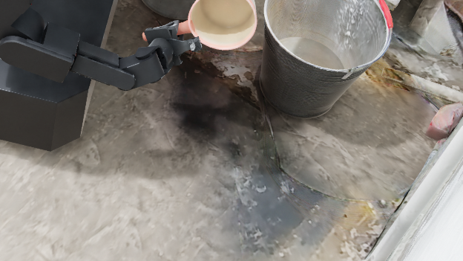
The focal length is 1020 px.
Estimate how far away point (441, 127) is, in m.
2.774
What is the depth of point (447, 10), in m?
2.912
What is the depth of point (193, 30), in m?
2.461
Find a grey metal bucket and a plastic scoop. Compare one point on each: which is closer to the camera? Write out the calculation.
Grey metal bucket: at (314, 18), depth ≈ 281.3 cm
Plastic scoop: at (234, 10), depth ≈ 251.7 cm
Depths: 251.7 < 281.3
Answer: plastic scoop
